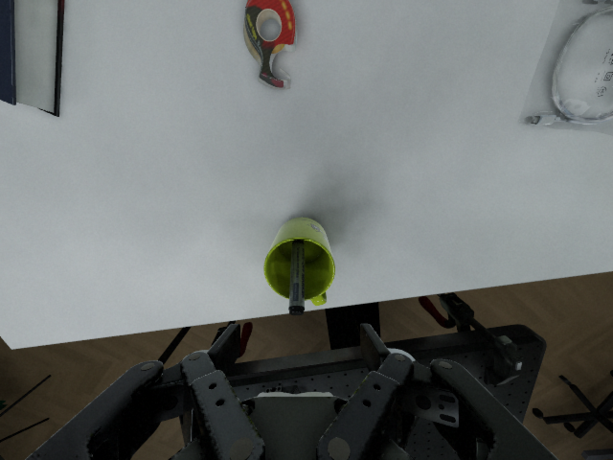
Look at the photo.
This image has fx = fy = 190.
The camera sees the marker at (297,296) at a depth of 22.4 cm.
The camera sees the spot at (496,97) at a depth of 25.3 cm.
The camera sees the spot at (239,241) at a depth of 31.8 cm.
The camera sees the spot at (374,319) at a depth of 71.6 cm.
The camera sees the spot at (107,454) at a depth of 6.5 cm.
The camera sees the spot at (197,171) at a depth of 28.2 cm.
